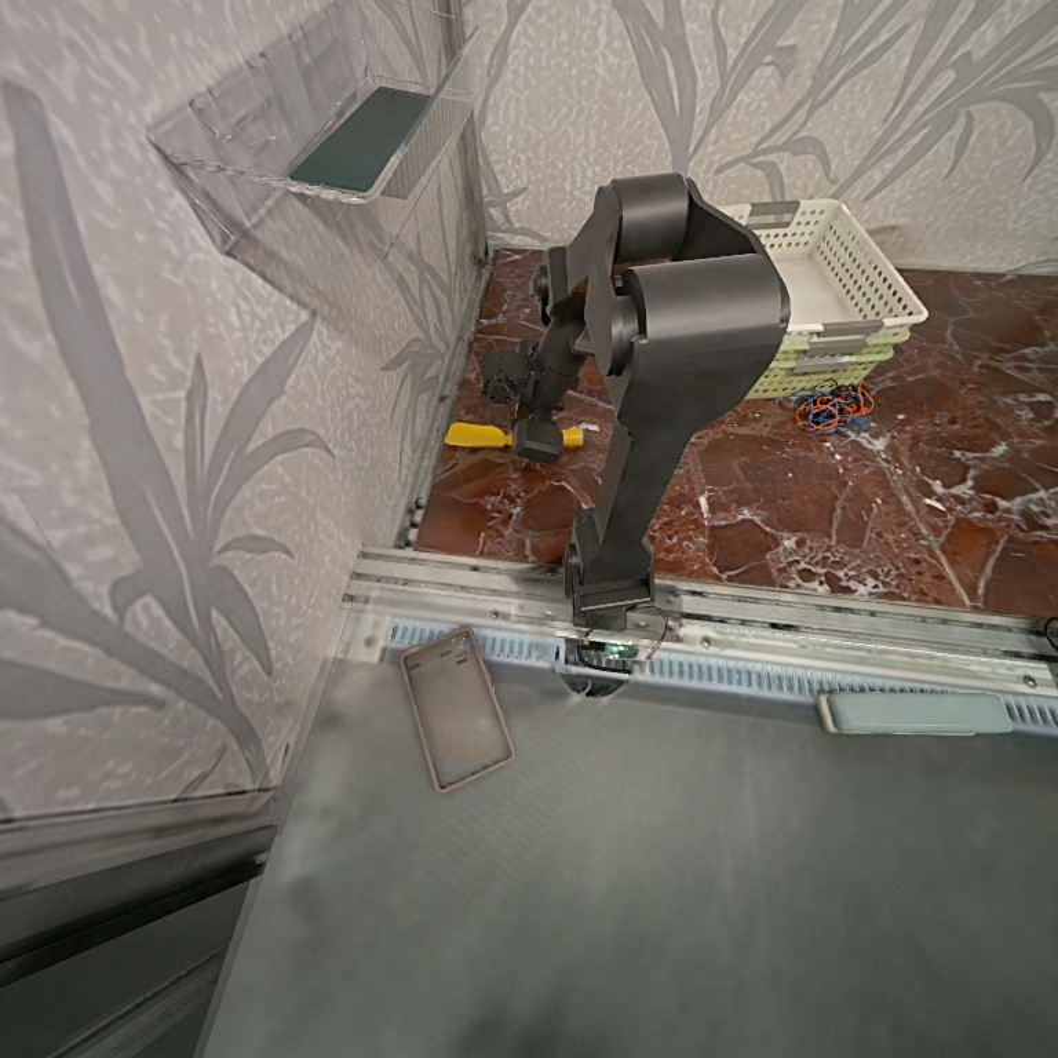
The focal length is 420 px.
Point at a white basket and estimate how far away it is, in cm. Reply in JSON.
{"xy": [813, 287], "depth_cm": 70.1}
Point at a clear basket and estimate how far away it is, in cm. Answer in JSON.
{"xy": [397, 36], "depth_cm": 44.6}
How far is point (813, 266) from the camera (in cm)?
72.5
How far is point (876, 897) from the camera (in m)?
0.390
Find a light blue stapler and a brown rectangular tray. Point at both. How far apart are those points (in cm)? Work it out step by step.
Light blue stapler: at (965, 710), depth ≈ 41.1 cm
Brown rectangular tray: at (440, 693), depth ≈ 47.6 cm
Gap in the image plane ≈ 52.5 cm
Depth gap = 47.6 - 41.1 = 6.5 cm
Straight-line distance = √(gap in the image plane² + depth gap²) = √(52.5² + 6.5²) = 52.9 cm
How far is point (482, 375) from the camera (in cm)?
50.1
